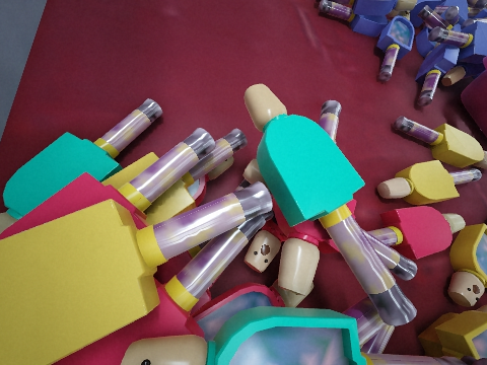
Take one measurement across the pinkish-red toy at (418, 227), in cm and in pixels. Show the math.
True size ≈ 7.7 cm
Endpoints: (392, 209), (448, 247)
Size in pixels = √((448 - 392)² + (247 - 209)²) = 68 px
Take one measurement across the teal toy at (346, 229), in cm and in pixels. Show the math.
True size ≈ 18.4 cm
Endpoints: (244, 95), (413, 317)
Size in pixels = √((413 - 244)² + (317 - 95)²) = 279 px
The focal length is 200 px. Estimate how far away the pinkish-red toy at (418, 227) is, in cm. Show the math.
Distance = focal length · true size / size in pixels = 200 · 7.7 / 68 = 22.6 cm
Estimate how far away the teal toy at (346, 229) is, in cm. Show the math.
Distance = focal length · true size / size in pixels = 200 · 18.4 / 279 = 13.2 cm
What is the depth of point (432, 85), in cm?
36.2
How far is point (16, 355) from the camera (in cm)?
7.4
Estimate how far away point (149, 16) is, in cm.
30.2
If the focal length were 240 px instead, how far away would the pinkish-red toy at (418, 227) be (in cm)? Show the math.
Distance = focal length · true size / size in pixels = 240 · 7.7 / 68 = 27.2 cm
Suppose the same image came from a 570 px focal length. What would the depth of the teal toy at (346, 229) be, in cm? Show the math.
Distance = focal length · true size / size in pixels = 570 · 18.4 / 279 = 37.6 cm
